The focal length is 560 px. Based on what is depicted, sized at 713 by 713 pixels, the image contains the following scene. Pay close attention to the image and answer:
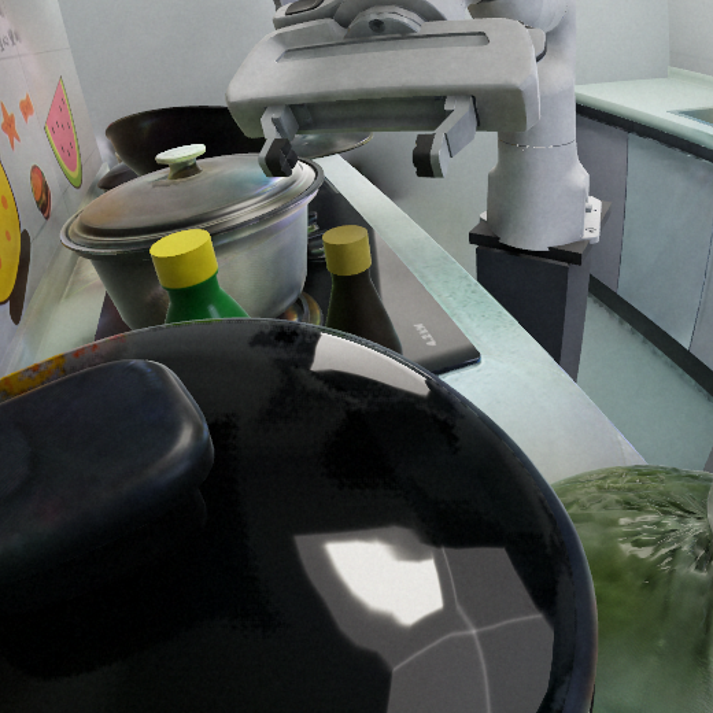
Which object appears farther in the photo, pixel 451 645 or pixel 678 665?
pixel 678 665

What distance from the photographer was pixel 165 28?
1.277m

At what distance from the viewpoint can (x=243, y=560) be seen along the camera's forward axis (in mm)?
127

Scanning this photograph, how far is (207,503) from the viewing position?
14.1cm

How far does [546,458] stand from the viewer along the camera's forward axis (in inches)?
17.83

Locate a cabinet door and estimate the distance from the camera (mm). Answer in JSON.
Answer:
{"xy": [671, 261], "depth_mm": 1505}

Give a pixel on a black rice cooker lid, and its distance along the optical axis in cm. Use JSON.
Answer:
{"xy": [117, 635], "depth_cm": 10.8}

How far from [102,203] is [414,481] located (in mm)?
516

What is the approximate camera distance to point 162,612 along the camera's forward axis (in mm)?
114

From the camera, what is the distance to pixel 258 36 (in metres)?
1.366

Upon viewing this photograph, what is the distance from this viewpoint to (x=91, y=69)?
1.273 meters

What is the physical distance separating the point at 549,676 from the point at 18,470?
0.410 ft

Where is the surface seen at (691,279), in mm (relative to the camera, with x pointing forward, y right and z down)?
(1437, 990, -203)

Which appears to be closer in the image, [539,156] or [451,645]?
[451,645]

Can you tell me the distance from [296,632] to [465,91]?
0.876 feet

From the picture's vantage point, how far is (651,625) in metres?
0.259

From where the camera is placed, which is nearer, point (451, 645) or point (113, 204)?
point (451, 645)

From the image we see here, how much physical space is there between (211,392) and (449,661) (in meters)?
0.117

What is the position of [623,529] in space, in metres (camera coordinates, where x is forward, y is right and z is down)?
(0.302, 0.162, 0.105)
